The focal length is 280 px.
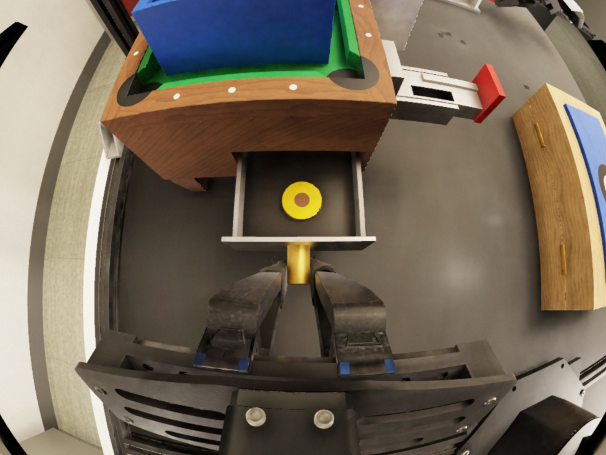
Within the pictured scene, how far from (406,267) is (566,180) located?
19.8cm

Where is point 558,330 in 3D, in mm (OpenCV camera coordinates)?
(297, 120, 208)

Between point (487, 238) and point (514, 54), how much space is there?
0.351m

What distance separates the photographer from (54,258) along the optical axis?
95.5cm

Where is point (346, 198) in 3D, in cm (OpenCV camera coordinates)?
(2.9, -1.9, 18.3)

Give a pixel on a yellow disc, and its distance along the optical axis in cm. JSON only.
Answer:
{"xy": [309, 197], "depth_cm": 17.9}

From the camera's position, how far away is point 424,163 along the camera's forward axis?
0.248m

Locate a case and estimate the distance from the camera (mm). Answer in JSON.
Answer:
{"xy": [556, 162], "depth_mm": 197}

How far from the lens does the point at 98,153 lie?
3.515 feet

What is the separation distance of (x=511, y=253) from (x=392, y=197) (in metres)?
0.145

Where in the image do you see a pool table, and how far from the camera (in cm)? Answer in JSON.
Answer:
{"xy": [155, 122], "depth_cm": 12.0}

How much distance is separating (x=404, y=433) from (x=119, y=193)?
0.283 m

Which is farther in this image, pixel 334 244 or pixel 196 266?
pixel 196 266

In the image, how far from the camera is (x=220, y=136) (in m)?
0.140

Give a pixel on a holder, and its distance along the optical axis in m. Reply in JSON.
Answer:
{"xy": [459, 0], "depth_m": 0.320}

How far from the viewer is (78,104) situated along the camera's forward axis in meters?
1.129

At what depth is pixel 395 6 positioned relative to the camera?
0.142 metres

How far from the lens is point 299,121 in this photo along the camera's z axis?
129 millimetres

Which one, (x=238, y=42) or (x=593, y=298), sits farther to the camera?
(x=593, y=298)

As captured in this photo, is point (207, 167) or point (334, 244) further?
point (207, 167)

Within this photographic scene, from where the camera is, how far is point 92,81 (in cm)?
118.9
